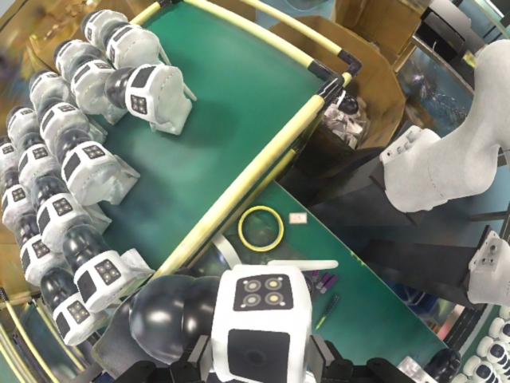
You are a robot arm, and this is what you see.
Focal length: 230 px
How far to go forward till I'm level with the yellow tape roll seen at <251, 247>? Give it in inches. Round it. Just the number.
12

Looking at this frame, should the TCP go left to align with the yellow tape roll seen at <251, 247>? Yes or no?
yes

